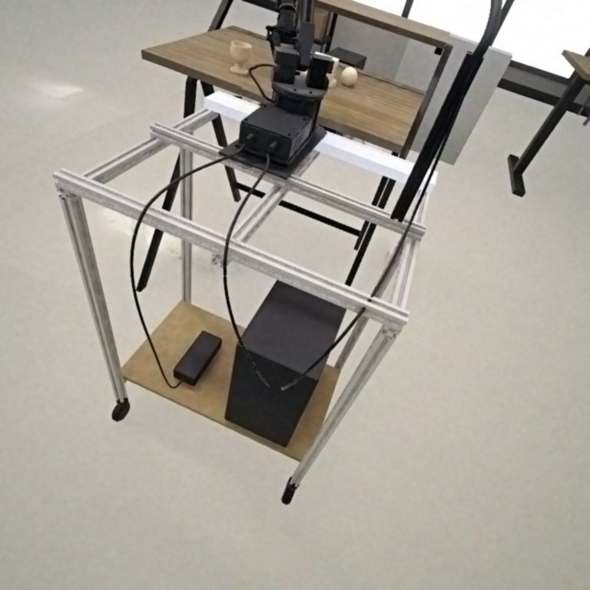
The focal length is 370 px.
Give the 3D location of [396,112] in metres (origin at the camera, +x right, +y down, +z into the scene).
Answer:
(0.249, -0.449, 0.919)

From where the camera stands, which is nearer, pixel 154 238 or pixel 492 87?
pixel 154 238

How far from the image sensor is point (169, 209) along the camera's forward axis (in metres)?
1.249

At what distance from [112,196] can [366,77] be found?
883 millimetres

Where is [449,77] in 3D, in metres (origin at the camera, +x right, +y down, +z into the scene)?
(0.957, -1.353, 2.320)

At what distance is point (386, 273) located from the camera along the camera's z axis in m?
0.489

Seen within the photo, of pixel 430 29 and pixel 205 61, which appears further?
pixel 430 29

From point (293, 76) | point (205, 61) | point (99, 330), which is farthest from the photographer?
point (205, 61)

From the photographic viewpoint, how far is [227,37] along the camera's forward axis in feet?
3.493

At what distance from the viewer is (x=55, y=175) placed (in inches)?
19.60

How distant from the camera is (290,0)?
87.2 cm

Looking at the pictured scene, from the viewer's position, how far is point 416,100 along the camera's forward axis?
102.6 centimetres

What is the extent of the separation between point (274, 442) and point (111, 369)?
40.6cm

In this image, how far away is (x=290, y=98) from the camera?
644 millimetres

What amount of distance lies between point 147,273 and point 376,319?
102.5 centimetres

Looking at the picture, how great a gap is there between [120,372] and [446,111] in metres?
0.827

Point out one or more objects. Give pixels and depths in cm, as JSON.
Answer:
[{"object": "wooden cup", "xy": [240, 48], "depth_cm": 82.9}]

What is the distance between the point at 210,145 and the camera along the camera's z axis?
646mm
